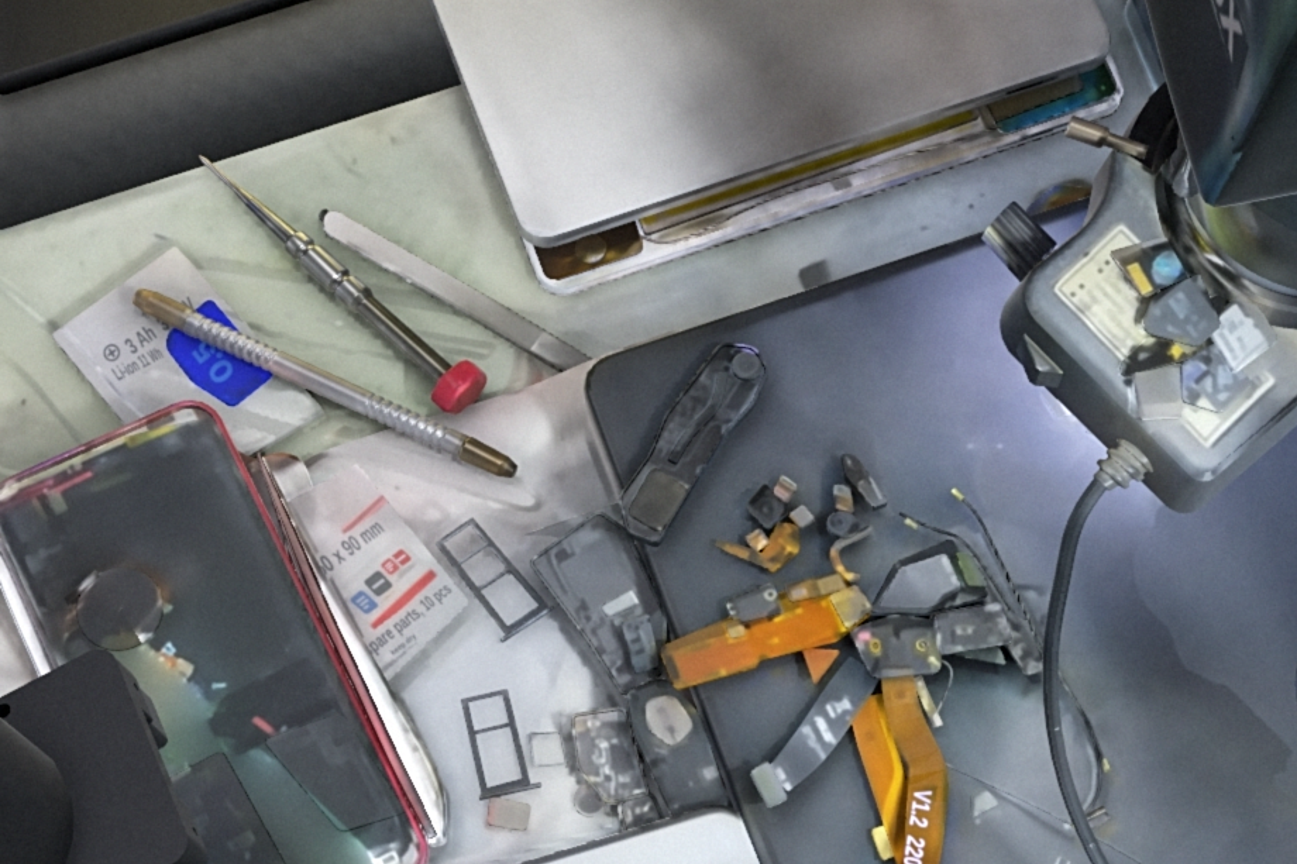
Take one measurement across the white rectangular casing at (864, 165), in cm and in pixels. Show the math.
Actual span ≈ 20.9 cm
Opposite edges: (531, 266), (1123, 87)
Span in pixels = sqrt((1123 - 531)^2 + (266 - 87)^2) = 618 px
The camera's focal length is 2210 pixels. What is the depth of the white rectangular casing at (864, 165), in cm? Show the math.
Distance = focal length * actual span / span in pixels = 2210 * 20.9 / 618 = 74.7 cm
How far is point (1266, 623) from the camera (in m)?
0.67
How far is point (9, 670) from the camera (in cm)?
67.0
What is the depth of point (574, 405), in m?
0.71
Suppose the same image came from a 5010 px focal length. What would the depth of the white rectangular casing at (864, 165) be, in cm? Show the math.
Distance = focal length * actual span / span in pixels = 5010 * 20.9 / 618 = 169.4 cm
